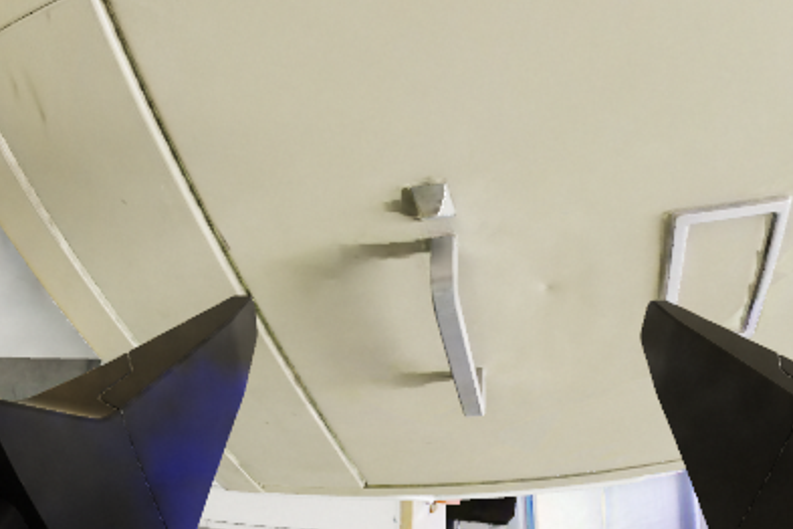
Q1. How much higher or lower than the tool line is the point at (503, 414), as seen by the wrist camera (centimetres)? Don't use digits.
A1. down by fourteen centimetres

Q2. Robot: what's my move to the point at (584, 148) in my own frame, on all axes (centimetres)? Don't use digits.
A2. right by five centimetres, up by two centimetres, forward by eight centimetres

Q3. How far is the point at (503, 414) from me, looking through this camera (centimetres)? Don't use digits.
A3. twenty-nine centimetres

